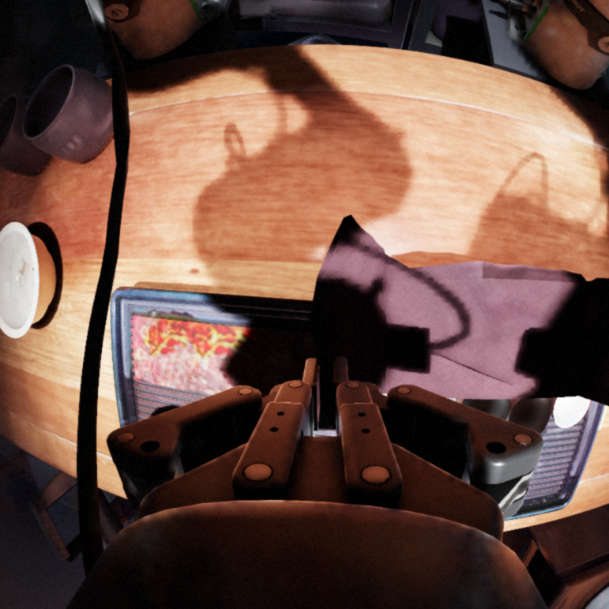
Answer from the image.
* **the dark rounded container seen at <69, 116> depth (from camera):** 27.8 cm
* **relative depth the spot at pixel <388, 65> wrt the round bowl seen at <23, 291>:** -8.9 cm
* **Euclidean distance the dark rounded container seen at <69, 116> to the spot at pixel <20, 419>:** 57.0 cm
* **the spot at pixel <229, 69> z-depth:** 33.8 cm
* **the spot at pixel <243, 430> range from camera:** 11.1 cm
